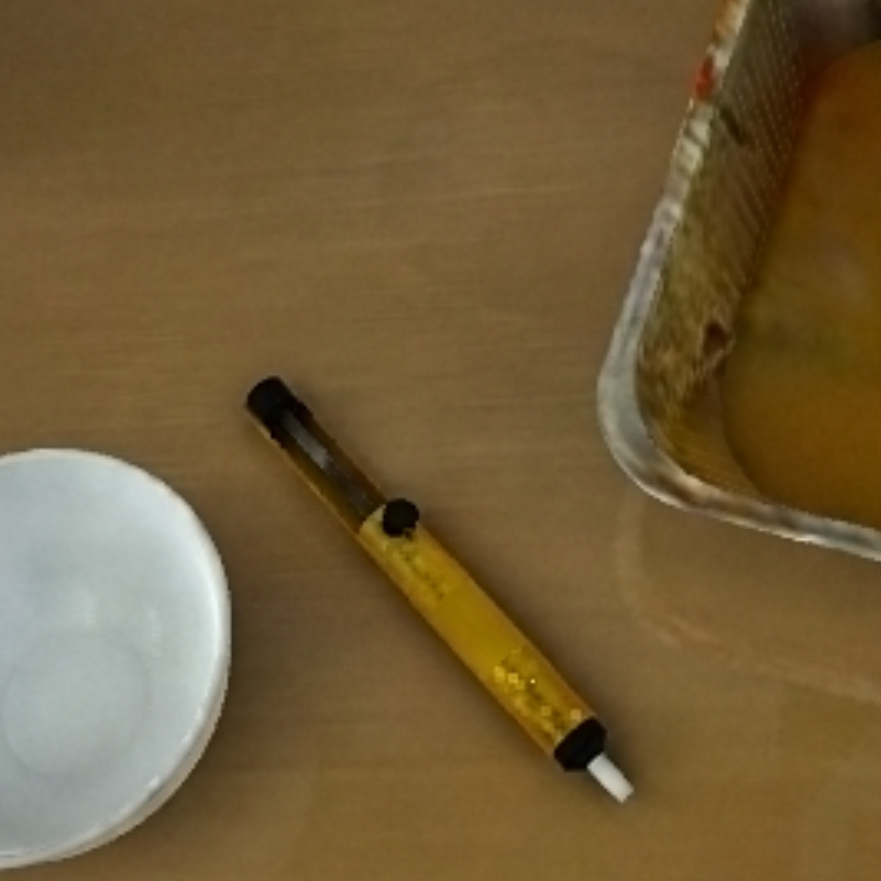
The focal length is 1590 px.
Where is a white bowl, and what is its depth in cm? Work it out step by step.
Pixel: (51, 592)
Opposite edges: (18, 452), (18, 867)
Size in the image = 867 - 452 = 415 px
Physical size ≈ 12.7 cm
Distance = focal length * physical size / size in the image = 1590 * 12.7 / 415 = 48.7 cm
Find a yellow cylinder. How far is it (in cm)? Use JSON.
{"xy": [546, 707], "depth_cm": 48.5}
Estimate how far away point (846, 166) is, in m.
0.590
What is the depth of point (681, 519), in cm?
53.2
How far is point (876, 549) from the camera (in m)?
0.453
